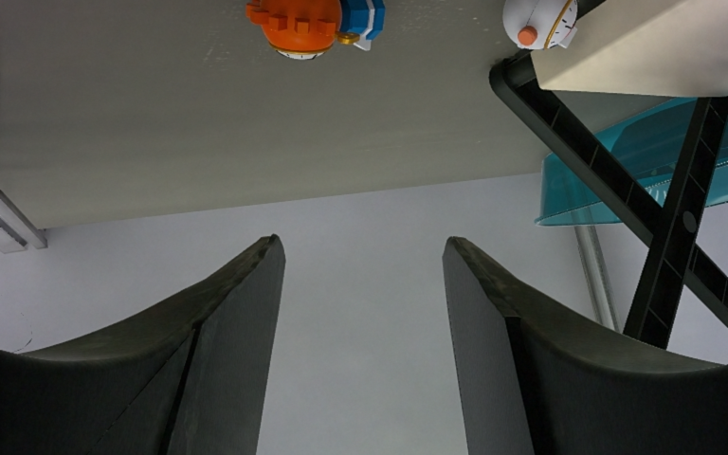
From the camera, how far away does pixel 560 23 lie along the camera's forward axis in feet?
0.719

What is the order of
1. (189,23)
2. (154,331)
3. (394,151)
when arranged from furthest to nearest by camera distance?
1. (394,151)
2. (189,23)
3. (154,331)

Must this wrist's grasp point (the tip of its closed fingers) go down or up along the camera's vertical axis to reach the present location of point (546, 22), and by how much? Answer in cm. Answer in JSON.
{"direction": "up", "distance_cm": 8.4}

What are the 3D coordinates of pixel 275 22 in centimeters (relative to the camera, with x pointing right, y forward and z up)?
(-3.0, 17.9, 6.8)

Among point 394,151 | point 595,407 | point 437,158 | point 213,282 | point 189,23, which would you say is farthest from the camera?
point 437,158

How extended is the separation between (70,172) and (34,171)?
0.073 feet

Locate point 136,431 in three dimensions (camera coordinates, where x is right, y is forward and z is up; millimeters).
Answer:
(-28, 66, -25)

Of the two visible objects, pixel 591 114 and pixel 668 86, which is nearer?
pixel 668 86

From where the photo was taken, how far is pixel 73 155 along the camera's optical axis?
0.333 m

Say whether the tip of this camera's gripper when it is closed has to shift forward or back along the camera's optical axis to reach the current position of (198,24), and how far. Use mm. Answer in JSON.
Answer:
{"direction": "forward", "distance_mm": 74}

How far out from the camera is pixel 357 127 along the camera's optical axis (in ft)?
1.273

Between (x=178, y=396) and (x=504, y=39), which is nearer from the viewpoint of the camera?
(x=178, y=396)

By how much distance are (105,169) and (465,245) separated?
1.031 ft

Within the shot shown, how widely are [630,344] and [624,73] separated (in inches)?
10.07

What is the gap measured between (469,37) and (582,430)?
0.809 ft

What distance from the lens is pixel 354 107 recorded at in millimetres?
346

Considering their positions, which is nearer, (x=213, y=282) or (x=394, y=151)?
(x=213, y=282)

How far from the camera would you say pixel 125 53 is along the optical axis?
0.744ft

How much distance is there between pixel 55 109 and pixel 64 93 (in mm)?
20

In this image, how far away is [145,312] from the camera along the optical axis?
9.0 cm

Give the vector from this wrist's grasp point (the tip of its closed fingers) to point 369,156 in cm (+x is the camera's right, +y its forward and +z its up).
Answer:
(0.5, 33.6, 6.3)

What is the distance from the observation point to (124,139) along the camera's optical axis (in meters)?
0.323

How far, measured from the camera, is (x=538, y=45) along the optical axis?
0.228 m

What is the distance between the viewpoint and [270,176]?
0.479 meters

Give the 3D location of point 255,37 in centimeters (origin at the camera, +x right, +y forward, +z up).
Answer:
(-4.7, 23.5, 8.3)

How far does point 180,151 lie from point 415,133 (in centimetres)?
18.1

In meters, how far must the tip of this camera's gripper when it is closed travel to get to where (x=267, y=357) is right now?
0.041
